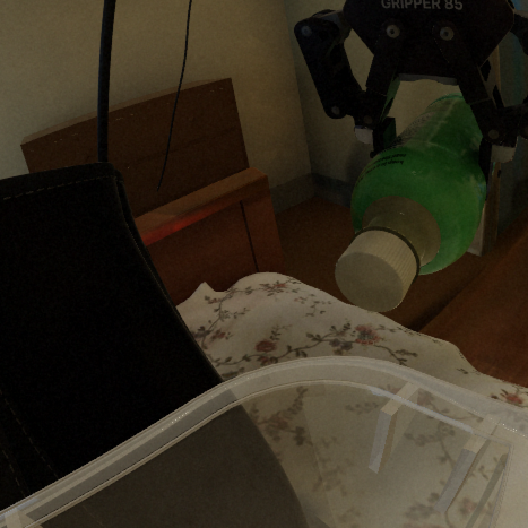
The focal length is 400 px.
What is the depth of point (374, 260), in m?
0.144
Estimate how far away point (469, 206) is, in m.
0.170
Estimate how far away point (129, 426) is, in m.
0.167
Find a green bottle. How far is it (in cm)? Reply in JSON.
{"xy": [404, 183], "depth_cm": 17.0}
